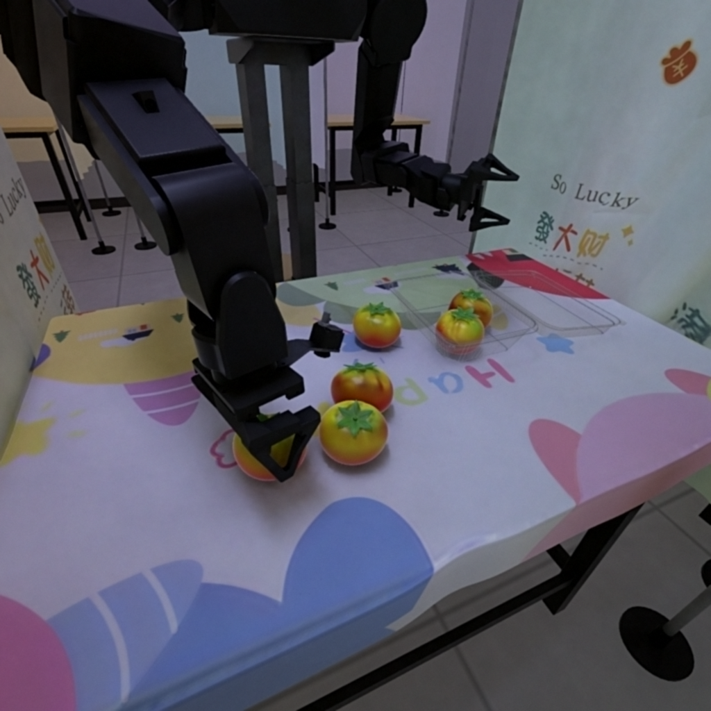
Subtracting the depth of the red yellow tomato at column 356, row 422 from that of the clear plastic box at column 519, row 306 gives 23cm.
Comparing point column 464, row 402 and point column 707, row 579, the more distant object is point column 707, row 579.
By my estimate, point column 80, row 680 is 28cm from the camera.
Checking point column 266, row 668 against point column 435, row 261, the one with less depth is point column 266, row 668.
The vector from point column 707, row 579 to the red yellow tomato at column 356, row 422 has a length of 126cm.
The camera is separated from point column 111, row 342 by 62cm.
